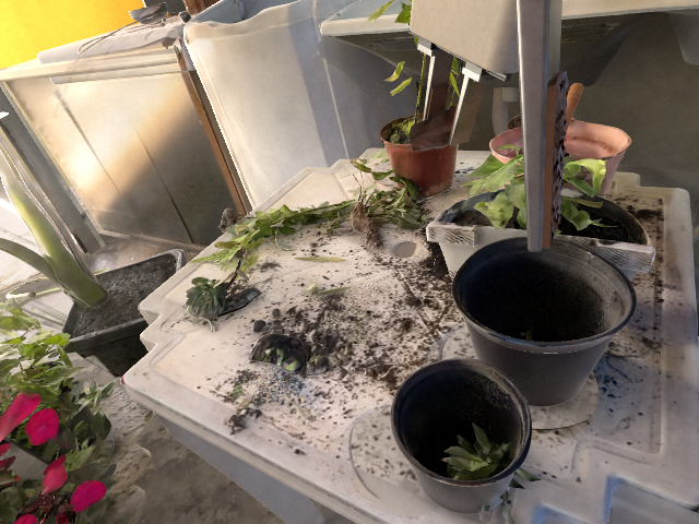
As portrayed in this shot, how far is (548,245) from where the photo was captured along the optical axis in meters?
0.127

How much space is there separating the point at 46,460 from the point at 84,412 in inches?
5.54

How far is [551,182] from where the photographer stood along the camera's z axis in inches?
4.65

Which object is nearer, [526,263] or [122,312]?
[526,263]

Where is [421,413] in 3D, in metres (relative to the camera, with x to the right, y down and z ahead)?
(0.063, 0.132, 0.366)

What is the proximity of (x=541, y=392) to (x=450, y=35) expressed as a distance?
1.131 ft

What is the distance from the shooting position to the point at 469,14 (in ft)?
1.245

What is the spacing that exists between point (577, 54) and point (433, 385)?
2.491 feet

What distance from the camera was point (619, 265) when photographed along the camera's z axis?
1.278 feet

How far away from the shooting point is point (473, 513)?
32.7 cm

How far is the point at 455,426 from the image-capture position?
1.265ft

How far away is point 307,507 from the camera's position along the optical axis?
92.9 cm

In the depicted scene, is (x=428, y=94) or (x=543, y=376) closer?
(x=543, y=376)

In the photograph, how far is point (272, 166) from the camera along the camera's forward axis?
3.919ft

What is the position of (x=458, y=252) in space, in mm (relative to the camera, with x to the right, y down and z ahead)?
(126, -11, 485)

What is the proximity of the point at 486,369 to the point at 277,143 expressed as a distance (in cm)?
94.8

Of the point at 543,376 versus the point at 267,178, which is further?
the point at 267,178
